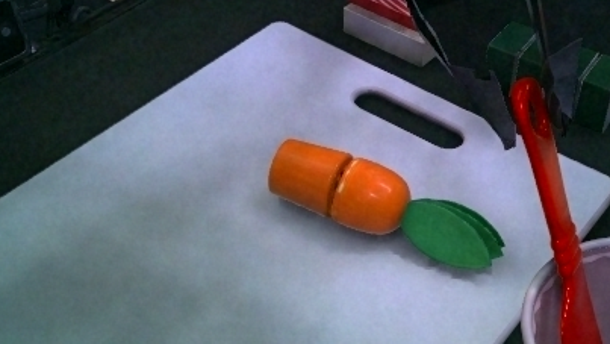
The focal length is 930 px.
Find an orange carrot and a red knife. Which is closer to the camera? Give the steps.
Orange carrot: at (367, 211), depth ≈ 49.6 cm
Red knife: at (572, 276), depth ≈ 35.8 cm
Compare the depths: 35.8 < 49.6
Closer to the camera: red knife
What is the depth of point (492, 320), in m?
0.475
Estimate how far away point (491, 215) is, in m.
0.535
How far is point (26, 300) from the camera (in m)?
0.470
